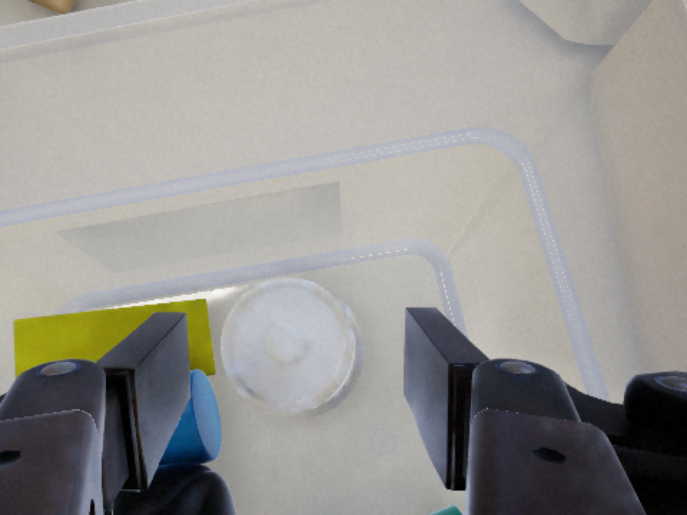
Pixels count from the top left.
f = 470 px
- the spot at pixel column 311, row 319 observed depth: 0.132 m.
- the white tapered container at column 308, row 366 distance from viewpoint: 0.129 m.
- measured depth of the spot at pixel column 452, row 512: 0.147 m.
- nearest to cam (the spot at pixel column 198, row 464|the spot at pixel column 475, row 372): The spot at pixel column 475, row 372.
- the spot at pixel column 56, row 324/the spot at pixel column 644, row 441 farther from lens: The spot at pixel column 56, row 324.
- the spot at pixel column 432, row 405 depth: 0.087 m.
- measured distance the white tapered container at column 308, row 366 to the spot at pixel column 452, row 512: 0.067 m.
